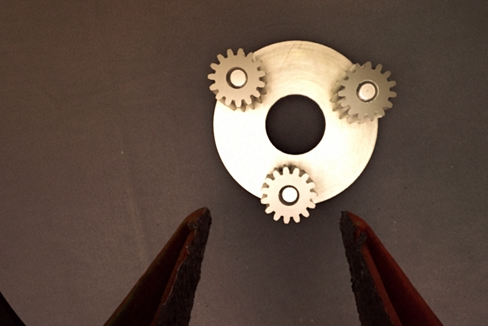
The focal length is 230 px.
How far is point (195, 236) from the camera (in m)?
0.084
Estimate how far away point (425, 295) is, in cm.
20.4
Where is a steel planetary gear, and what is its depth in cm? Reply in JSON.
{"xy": [365, 110], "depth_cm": 16.3}
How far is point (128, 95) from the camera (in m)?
0.200
